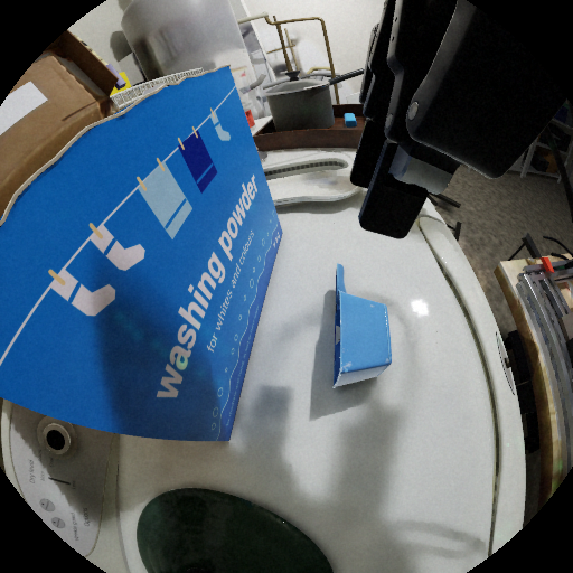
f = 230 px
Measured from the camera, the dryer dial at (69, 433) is 15.9 cm away.
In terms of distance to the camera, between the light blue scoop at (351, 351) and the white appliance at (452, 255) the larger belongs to the white appliance.
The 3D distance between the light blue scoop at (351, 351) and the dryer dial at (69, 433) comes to 35.2 cm.
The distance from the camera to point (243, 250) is 22.4 cm.
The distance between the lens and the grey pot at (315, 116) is 50.2 cm.
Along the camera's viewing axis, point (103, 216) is 8.1 cm out.
